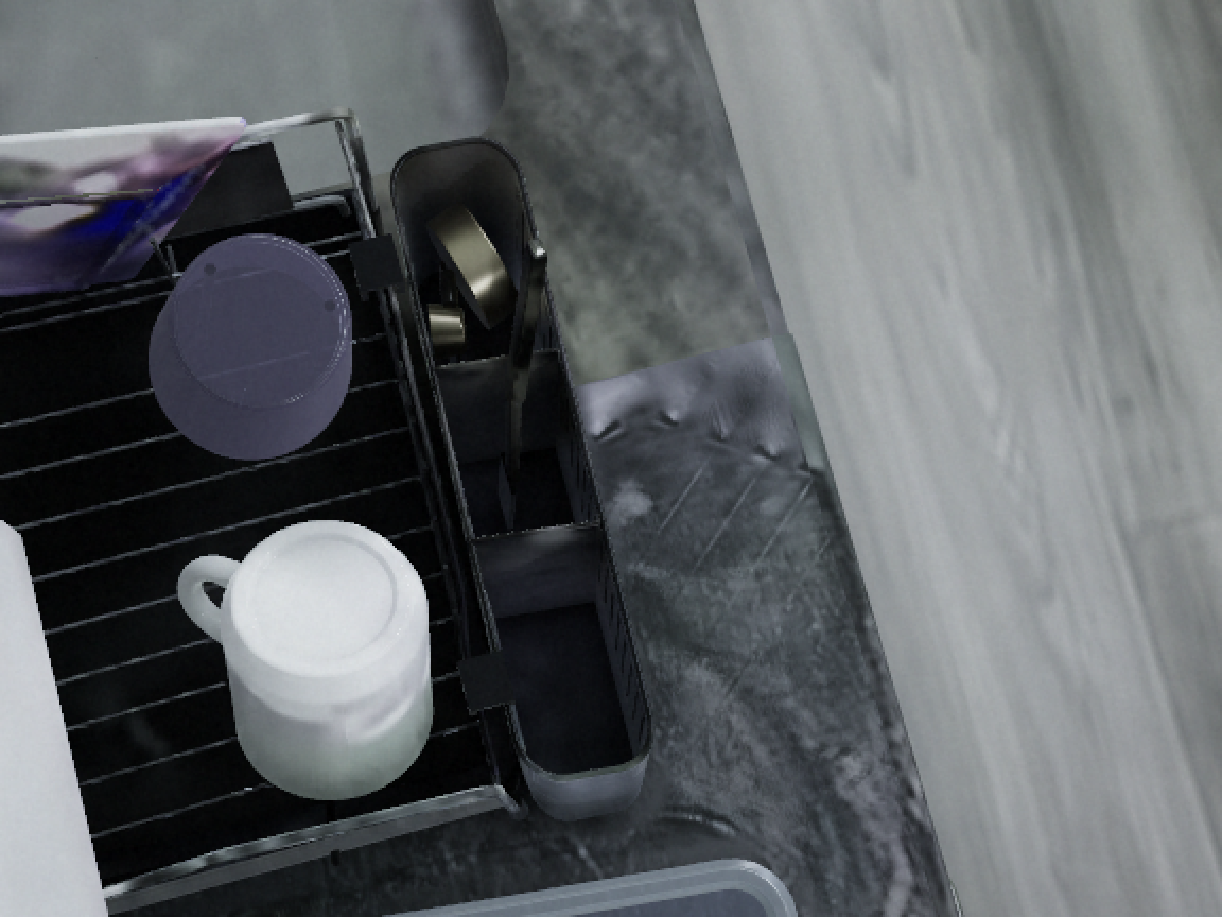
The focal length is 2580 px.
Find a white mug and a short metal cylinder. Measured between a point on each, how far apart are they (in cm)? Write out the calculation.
White mug: pixel (310, 593), depth ≈ 95.9 cm
Short metal cylinder: pixel (469, 262), depth ≈ 105.6 cm
Offset in the image plane ≈ 14.1 cm
Depth offset = 105.6 - 95.9 = 9.7 cm
Total distance = sqrt(offset in the image plane^2 + depth offset^2) = sqrt(14.1^2 + 9.7^2) = 17.1 cm
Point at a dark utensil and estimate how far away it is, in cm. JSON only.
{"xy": [510, 457], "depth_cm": 105.1}
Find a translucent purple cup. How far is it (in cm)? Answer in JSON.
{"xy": [264, 300], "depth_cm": 97.9}
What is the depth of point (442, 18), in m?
1.352
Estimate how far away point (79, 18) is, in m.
1.351
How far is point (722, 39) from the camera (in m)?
2.135
